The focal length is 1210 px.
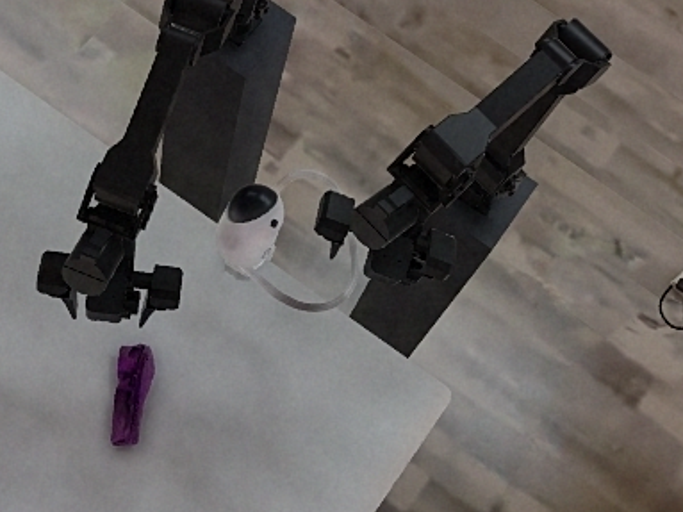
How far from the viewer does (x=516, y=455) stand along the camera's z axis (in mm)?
2632

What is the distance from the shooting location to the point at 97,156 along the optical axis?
1875 millimetres

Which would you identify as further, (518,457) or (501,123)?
(518,457)

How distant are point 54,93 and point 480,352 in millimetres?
1136

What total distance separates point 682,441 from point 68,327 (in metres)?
1.536

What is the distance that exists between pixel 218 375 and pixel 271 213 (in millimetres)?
457

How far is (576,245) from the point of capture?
2.846 m

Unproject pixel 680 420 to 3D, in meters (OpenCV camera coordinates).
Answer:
(0.762, 0.370, 2.735)

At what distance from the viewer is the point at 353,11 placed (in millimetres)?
2978

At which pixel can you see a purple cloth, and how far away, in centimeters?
[125,402], 169.5 centimeters

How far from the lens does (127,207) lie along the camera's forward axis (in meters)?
1.450

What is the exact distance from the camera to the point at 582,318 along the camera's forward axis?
2.780m

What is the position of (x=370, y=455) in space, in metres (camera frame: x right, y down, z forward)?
(0.042, 0.295, 1.773)

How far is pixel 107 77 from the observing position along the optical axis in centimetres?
279.9

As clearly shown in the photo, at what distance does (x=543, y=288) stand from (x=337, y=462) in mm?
1154

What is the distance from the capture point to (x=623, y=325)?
2793mm

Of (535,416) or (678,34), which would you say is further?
(678,34)
